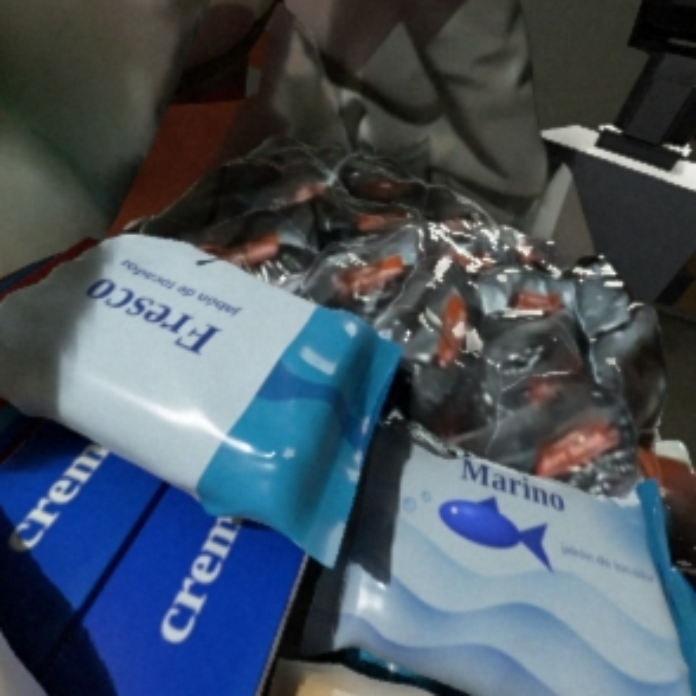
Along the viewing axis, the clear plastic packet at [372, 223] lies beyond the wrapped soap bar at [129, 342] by 0.111 metres.
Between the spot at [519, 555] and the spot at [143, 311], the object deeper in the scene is the spot at [519, 555].
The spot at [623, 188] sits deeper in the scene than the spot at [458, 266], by 0.081 metres.
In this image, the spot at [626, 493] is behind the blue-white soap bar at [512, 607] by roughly 0.027 metres.
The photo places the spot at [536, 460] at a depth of 0.141 metres.
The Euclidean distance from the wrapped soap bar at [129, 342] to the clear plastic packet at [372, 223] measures 0.145 metres.
